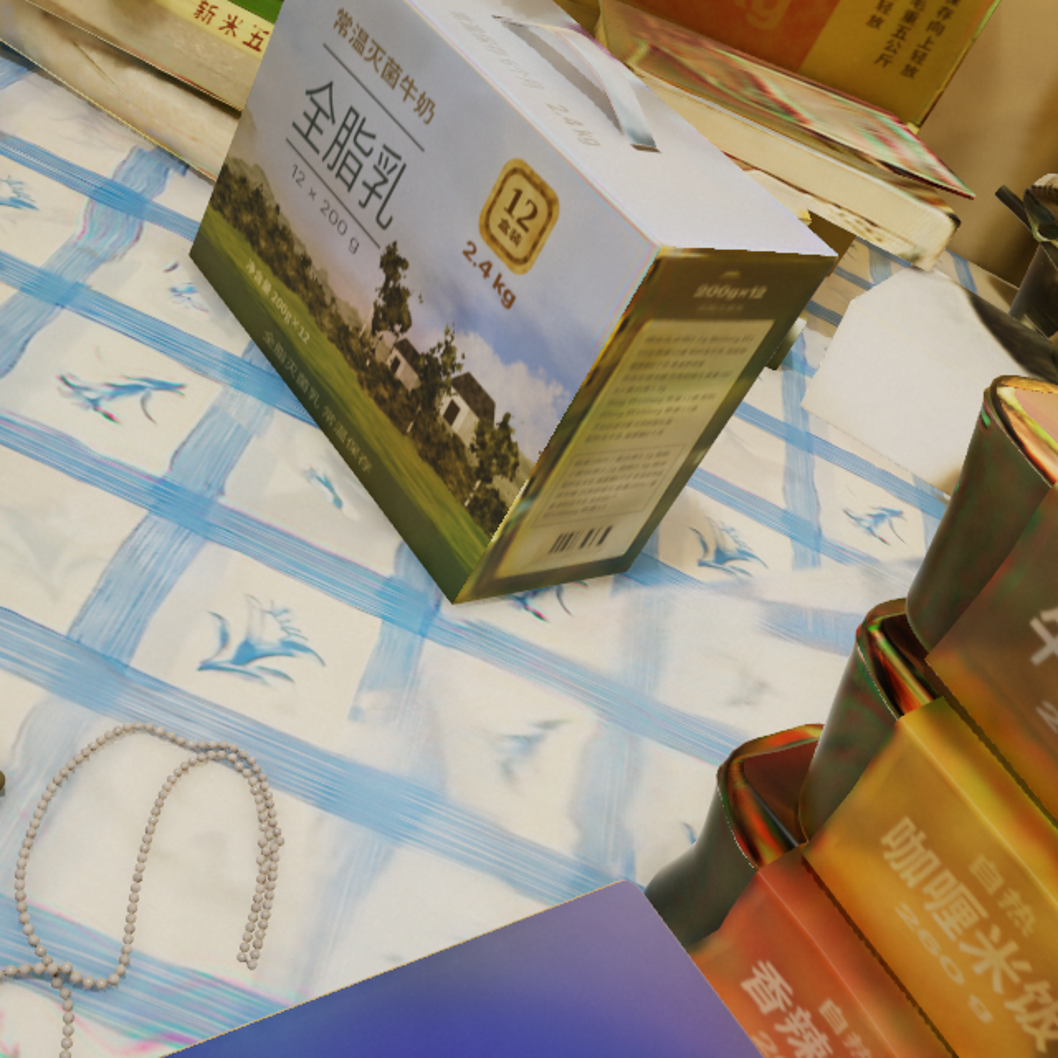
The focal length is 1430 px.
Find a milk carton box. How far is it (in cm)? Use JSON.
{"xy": [440, 171], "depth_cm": 64.6}
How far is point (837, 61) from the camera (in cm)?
115.2
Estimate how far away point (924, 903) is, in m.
0.47
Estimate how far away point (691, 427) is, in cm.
68.6
